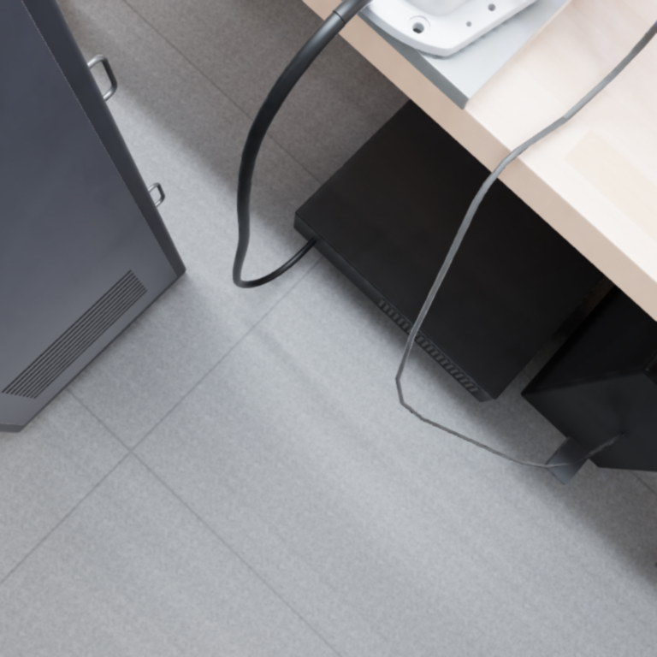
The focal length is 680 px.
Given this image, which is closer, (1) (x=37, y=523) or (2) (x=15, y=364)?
(2) (x=15, y=364)

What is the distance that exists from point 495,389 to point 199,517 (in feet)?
1.849

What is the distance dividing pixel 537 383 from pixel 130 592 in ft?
2.609

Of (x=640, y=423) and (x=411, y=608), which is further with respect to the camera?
(x=411, y=608)

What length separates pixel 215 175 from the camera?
129.7cm

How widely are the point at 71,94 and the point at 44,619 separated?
3.081ft

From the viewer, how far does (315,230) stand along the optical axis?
1.204 m

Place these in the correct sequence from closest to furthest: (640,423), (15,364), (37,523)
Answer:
1. (15,364)
2. (640,423)
3. (37,523)

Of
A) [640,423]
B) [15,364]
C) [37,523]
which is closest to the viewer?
[15,364]

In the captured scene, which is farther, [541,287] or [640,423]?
[541,287]

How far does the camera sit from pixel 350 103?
4.413 feet

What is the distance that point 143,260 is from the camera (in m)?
0.981

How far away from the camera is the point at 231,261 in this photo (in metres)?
1.273

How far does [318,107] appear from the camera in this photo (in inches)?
52.69

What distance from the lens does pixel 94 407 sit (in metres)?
1.208

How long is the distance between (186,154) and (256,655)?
2.998 ft

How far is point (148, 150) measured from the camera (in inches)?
50.96

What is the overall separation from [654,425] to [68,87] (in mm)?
835

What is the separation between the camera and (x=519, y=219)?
48.81 inches

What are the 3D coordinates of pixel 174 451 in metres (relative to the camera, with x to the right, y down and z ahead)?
(-0.274, 0.218, 1.207)

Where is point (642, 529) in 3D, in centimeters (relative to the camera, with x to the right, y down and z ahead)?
(57.8, 37.1, 125.5)

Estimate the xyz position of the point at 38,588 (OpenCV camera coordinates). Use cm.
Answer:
(-49.1, 44.1, 115.1)

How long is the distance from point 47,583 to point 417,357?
0.756 metres
